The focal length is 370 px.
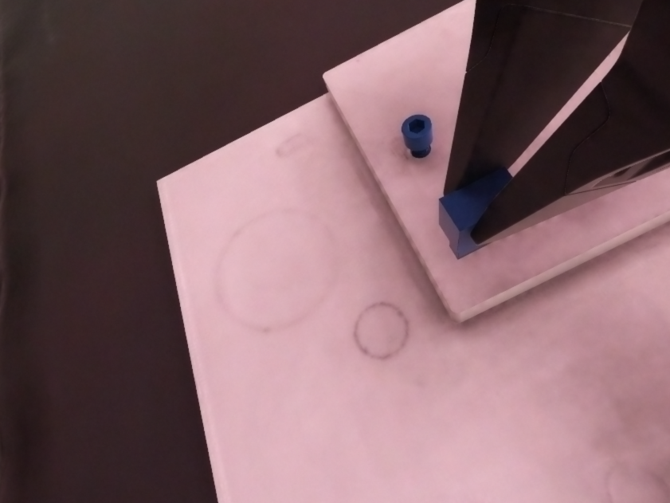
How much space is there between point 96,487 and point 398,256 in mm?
164

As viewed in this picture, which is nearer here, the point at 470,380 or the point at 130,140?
the point at 470,380

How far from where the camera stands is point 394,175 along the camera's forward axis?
0.16 meters

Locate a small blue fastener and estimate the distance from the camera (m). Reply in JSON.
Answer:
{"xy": [413, 129], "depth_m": 0.159}

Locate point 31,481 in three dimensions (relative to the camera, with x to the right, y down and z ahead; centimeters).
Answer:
(-13.2, 10.3, 17.6)

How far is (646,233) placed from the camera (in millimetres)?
130

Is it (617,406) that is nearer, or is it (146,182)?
(617,406)

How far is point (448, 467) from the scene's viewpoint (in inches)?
4.74

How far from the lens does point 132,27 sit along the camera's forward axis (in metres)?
0.33

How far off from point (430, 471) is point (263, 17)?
301 millimetres

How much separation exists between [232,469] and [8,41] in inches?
17.20

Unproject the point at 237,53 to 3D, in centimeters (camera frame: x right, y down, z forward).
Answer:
(-6.3, -13.4, 27.4)

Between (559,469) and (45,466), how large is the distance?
21.6 centimetres

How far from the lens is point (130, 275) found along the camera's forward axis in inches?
8.54

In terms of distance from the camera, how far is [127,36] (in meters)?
0.33

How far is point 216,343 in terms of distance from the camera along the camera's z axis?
17.3 cm

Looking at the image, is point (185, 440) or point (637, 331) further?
point (185, 440)

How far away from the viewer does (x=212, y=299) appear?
18.5cm
